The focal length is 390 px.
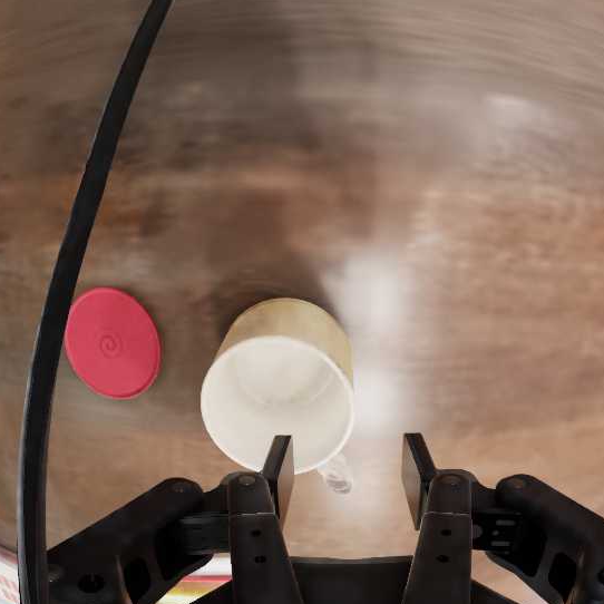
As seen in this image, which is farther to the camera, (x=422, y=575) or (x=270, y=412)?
(x=270, y=412)

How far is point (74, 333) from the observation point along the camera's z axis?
275 mm

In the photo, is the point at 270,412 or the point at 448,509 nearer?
the point at 448,509

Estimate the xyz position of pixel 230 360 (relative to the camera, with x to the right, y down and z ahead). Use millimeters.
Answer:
(-50, 41, 265)

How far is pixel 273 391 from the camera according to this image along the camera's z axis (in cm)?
27.4

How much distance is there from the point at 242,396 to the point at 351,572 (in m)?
0.207

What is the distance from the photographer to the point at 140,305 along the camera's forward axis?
0.883 ft

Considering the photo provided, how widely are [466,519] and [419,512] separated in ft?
0.122

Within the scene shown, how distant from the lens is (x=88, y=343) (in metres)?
0.276

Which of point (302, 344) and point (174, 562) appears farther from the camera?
point (302, 344)

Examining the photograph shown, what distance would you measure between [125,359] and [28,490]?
250 mm

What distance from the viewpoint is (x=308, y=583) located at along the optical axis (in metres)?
0.065

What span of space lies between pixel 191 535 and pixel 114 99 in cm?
10.9

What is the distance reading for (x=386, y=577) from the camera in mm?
65

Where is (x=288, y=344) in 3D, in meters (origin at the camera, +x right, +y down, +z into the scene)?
(-0.010, 0.030, 0.268)

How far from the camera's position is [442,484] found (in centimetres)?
9.6

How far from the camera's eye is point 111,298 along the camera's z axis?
0.269 metres
